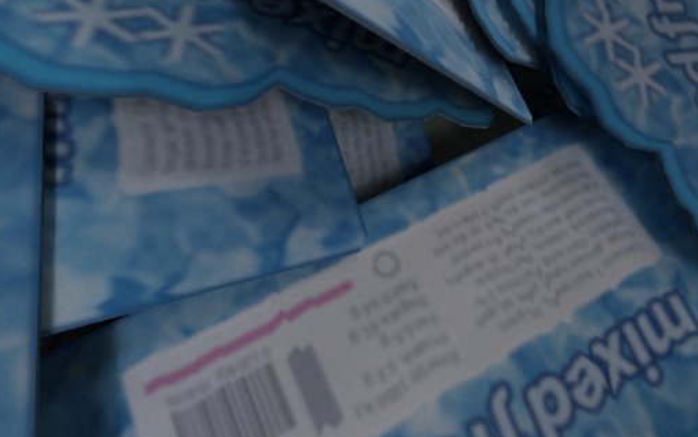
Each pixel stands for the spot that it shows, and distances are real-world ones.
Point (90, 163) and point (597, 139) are 4.2 inches apart.
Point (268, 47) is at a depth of 2.0 inches.
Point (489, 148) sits 2.6 inches from the camera.
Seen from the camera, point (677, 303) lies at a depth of 2.3 inches.
